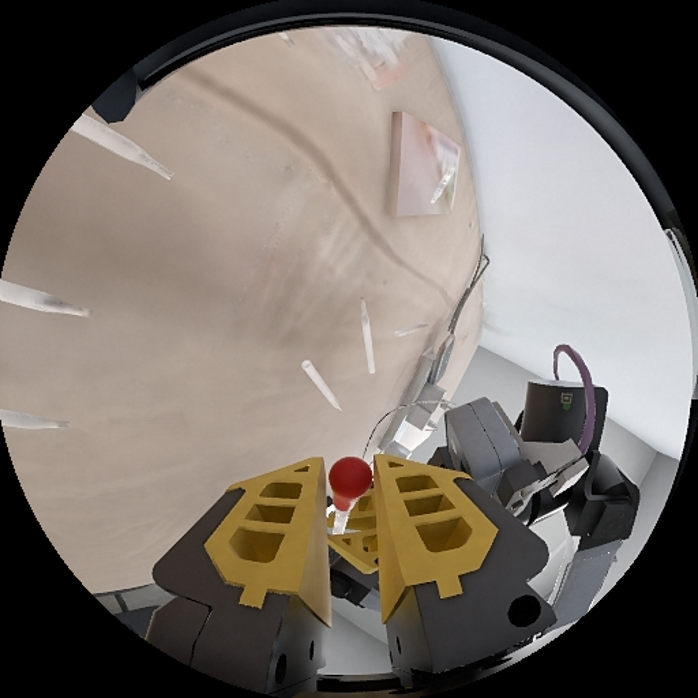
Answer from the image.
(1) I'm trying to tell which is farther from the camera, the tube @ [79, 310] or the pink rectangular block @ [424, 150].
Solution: the pink rectangular block
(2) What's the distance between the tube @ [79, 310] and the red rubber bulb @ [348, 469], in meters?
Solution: around 0.11 meters
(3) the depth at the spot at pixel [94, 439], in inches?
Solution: around 3 inches
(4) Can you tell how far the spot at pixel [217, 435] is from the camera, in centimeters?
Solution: around 14 centimeters
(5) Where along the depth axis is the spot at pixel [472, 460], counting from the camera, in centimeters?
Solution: around 8 centimeters
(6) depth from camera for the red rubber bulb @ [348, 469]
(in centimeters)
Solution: around 7 centimeters
